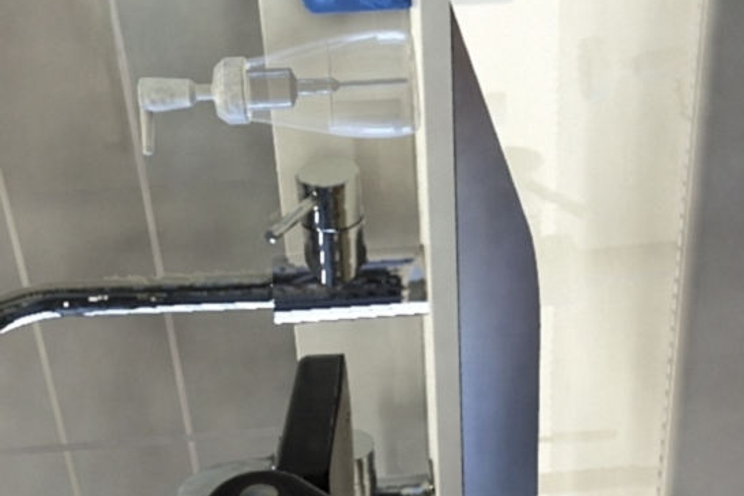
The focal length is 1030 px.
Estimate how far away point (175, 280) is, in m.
0.74
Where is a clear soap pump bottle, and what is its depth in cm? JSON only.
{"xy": [360, 100], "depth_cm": 66.4}
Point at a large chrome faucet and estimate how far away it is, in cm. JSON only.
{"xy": [146, 297], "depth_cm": 73.2}
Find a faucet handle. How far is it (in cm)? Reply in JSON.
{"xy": [338, 210], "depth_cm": 70.7}
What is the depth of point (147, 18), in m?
0.72
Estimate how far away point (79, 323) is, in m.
0.82
